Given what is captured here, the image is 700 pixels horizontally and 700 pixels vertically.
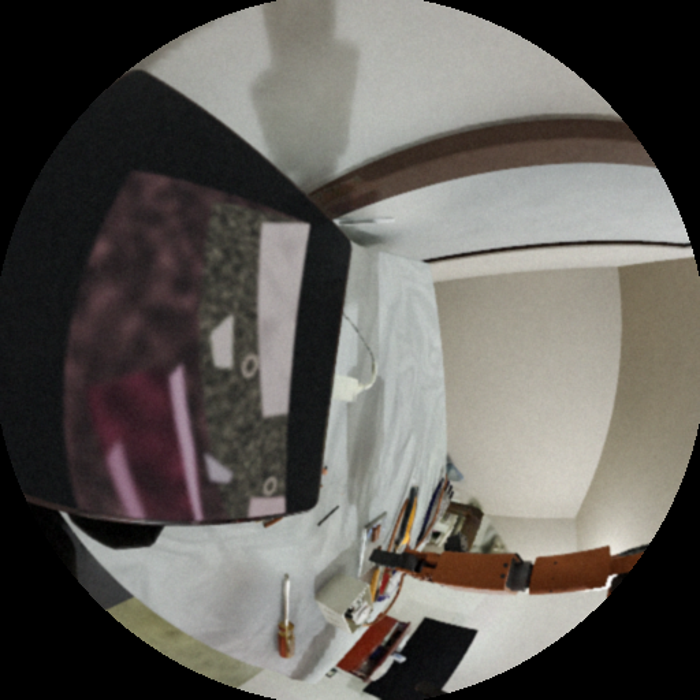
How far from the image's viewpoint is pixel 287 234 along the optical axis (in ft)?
0.315

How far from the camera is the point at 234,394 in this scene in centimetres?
7.6

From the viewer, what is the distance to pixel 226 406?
73mm

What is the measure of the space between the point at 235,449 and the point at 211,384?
24 millimetres

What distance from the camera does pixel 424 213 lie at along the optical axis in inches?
16.98

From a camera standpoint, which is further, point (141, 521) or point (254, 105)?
point (254, 105)

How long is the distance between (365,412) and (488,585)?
0.254 metres

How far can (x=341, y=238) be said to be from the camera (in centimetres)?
12.7

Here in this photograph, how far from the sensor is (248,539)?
156 mm

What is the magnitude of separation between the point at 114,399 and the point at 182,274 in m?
0.042

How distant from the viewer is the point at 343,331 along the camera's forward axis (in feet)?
0.917

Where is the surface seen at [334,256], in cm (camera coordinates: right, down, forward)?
(-0.8, -4.9, 12.2)

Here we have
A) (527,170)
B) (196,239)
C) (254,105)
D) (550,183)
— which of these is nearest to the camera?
(196,239)

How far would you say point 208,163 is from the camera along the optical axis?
0.062m

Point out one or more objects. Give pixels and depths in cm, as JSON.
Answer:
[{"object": "cream plastic wall box", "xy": [347, 592], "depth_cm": 20.6}, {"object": "metal plate", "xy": [365, 566], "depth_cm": 29.1}]

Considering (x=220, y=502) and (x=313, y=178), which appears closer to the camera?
(x=220, y=502)

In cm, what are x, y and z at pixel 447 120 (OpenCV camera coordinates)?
(9.6, -22.4, 15.2)

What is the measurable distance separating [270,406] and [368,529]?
13.00 inches
